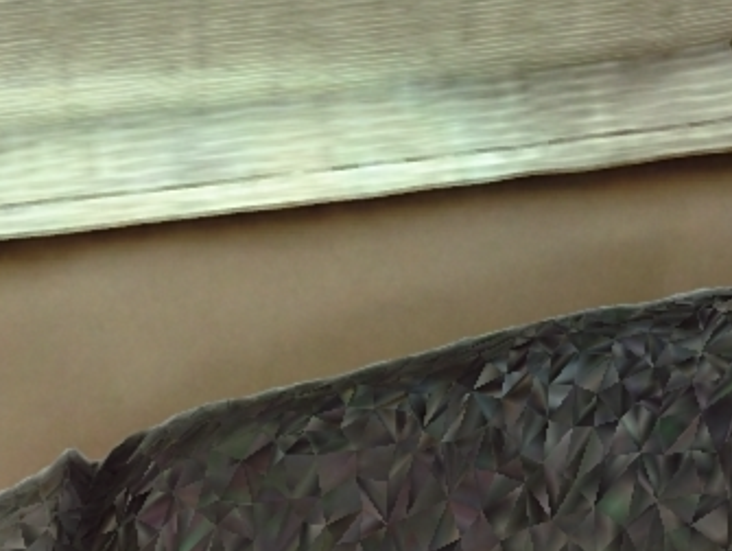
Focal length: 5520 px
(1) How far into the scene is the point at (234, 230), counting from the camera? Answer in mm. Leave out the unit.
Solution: 789
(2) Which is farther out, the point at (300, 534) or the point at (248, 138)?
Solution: point at (248, 138)
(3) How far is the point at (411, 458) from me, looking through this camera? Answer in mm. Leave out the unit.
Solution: 684
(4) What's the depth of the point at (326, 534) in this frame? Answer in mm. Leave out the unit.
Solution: 679
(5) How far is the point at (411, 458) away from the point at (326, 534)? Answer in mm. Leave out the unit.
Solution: 15
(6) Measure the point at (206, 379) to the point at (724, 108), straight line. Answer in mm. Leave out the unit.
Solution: 85
